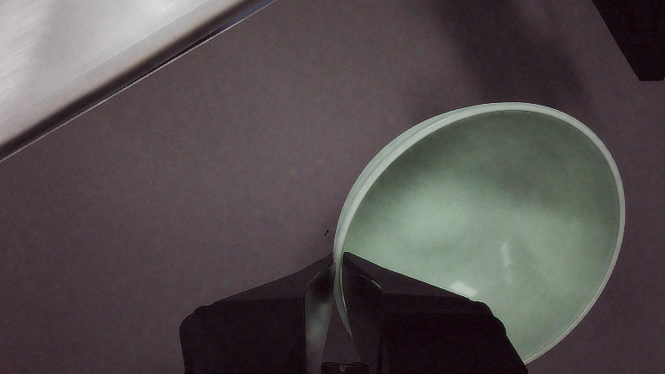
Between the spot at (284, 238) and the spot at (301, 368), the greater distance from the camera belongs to the spot at (284, 238).
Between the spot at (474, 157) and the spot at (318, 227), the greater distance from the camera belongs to the spot at (318, 227).
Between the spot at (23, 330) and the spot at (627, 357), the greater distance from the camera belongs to the spot at (627, 357).
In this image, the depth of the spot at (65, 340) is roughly 218 mm.
